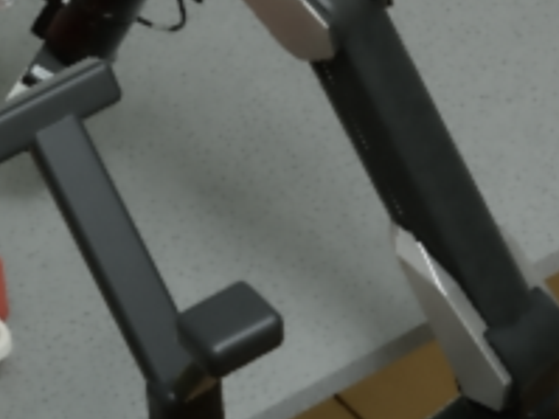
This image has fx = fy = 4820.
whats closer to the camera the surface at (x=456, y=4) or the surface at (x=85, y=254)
The surface at (x=85, y=254).
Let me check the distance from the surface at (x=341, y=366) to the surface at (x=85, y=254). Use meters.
About 0.52 metres.
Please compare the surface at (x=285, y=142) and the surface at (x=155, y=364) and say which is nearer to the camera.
The surface at (x=155, y=364).
